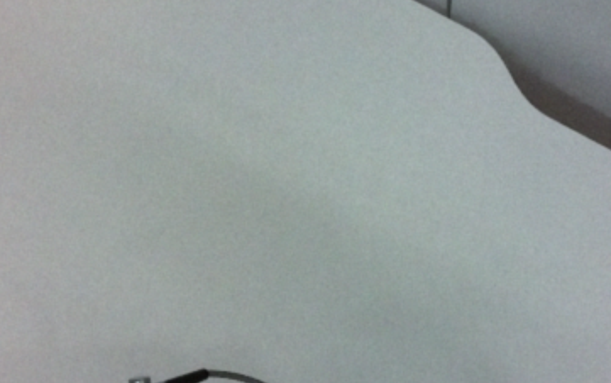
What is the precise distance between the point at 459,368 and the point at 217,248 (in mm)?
155

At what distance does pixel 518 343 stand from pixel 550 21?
0.598 ft

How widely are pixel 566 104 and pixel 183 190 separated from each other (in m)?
0.244

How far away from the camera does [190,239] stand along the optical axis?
1434 mm

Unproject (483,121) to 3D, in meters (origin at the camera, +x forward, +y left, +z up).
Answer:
(1.446, -0.103, 0.041)

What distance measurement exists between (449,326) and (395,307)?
3.3 centimetres

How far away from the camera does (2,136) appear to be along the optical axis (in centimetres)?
145.5

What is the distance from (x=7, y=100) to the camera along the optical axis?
1461 mm

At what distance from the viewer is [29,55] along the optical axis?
1.468 meters

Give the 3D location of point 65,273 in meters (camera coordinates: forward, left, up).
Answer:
(1.432, 0.138, -0.047)

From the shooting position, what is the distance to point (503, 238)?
1427mm

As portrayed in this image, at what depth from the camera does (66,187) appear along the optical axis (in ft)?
4.742

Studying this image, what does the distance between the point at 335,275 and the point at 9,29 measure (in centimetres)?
24.5

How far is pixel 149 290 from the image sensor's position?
1.427 metres

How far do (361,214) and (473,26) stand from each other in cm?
13.6

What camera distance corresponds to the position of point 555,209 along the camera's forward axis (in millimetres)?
1430

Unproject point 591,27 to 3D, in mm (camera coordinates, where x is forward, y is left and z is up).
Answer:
(1371, -157, 90)

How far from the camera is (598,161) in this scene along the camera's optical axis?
1437mm
